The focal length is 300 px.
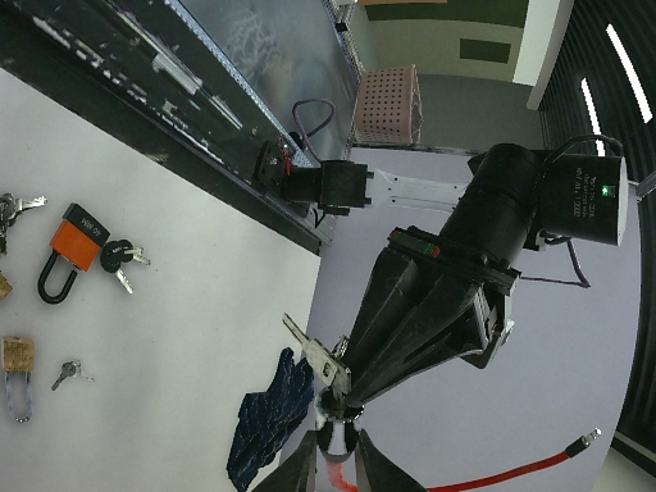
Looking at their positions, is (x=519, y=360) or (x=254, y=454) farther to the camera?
(x=519, y=360)

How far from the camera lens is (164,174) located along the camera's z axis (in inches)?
11.12

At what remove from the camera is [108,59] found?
0.18 metres

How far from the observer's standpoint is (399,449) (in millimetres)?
624

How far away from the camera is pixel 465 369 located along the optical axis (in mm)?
628

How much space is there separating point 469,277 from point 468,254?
14mm

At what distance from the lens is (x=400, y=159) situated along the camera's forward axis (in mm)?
810

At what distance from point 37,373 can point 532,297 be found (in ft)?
2.92

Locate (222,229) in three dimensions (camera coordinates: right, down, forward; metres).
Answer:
(-0.145, -0.022, 0.389)

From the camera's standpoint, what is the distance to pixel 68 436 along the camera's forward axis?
16.9 cm

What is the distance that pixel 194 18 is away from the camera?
25.3 cm

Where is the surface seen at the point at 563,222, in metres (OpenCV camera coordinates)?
(0.146, -0.015, 0.144)

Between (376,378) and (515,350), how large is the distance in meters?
0.67

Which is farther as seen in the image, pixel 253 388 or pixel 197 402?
pixel 253 388

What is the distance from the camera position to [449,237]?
174 mm

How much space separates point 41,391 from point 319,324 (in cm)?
66.6

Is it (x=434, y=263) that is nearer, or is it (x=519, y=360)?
(x=434, y=263)
